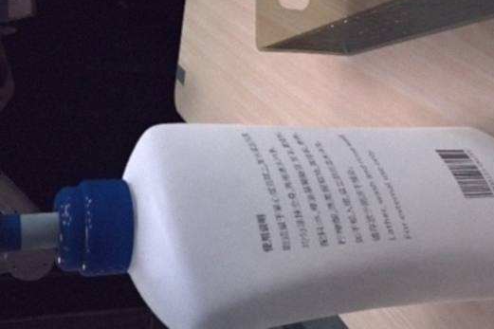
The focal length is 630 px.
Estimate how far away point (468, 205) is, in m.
0.288
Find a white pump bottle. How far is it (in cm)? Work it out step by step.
Position in the image: (428, 223)
Edges: (344, 127), (344, 313)
Size in pixels = 313 - 127 = 186 px
Physical size: about 8.8 cm
Distance = focal length * physical size / size in pixels = 630 * 8.8 / 186 = 29.8 cm
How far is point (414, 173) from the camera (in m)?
0.289
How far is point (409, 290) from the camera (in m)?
0.270
